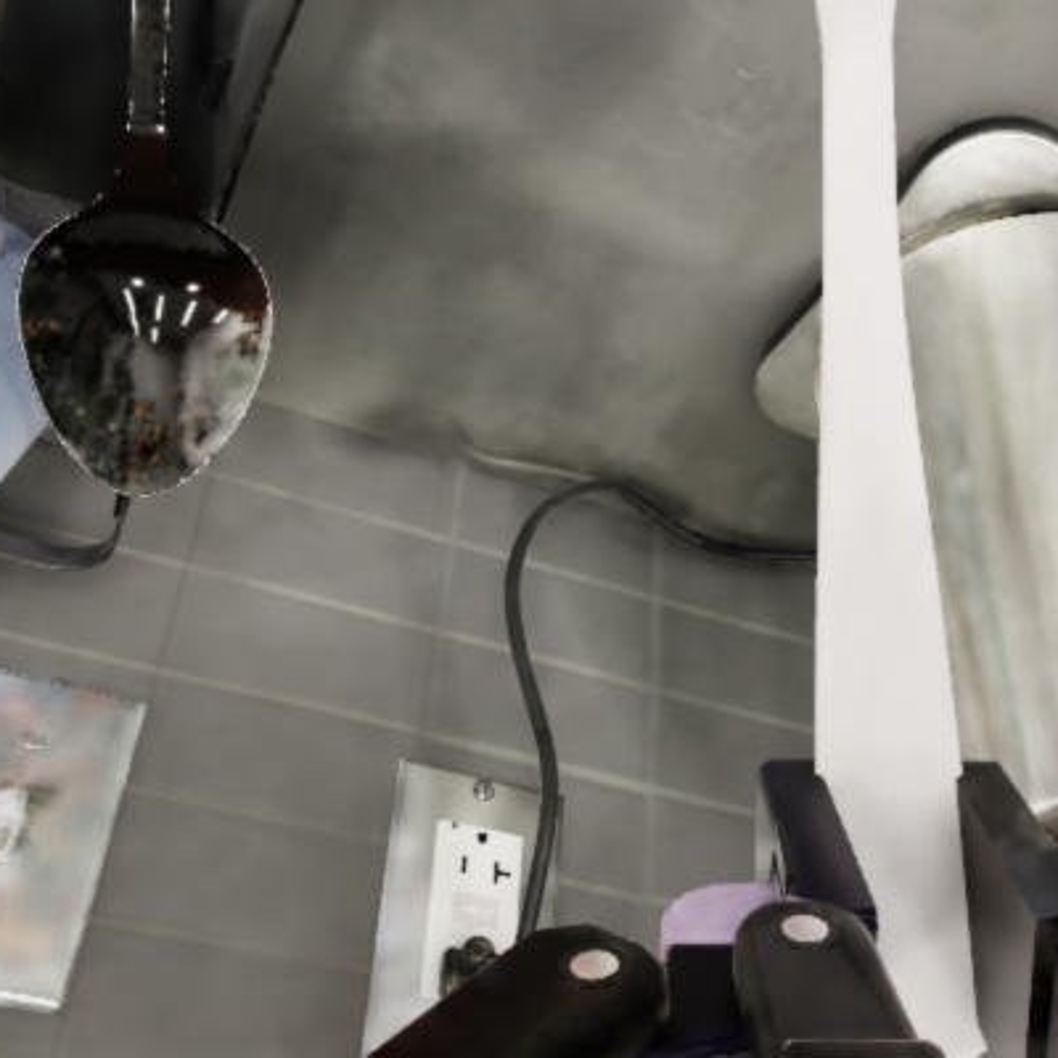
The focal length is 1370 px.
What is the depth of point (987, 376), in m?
0.443
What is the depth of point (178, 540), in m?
0.546
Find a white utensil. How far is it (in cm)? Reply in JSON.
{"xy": [876, 657], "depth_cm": 15.9}
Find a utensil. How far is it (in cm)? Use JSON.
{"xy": [112, 345], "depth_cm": 33.2}
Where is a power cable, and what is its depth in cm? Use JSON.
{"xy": [514, 609], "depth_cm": 50.1}
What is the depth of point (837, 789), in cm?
15.4
